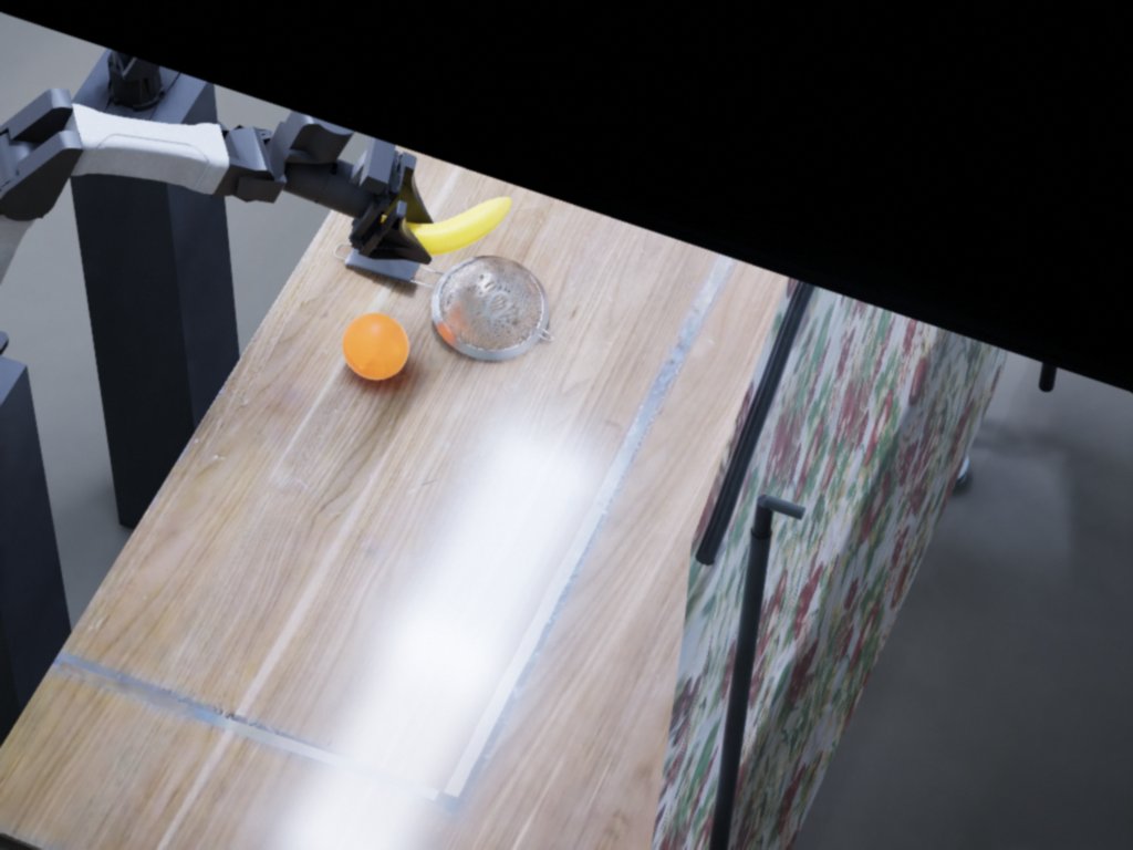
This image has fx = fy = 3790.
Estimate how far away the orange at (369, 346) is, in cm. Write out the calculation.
Real size ≈ 7.8 cm
Opposite edges: (342, 346), (409, 346)
Size in the image = 409 - 342 = 67 px
Depth = focal length × real size / size in the image = 3790 × 7.8 / 67 = 441.2 cm
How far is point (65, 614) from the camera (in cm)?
484.3
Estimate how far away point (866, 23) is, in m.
2.611
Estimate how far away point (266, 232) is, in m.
5.688
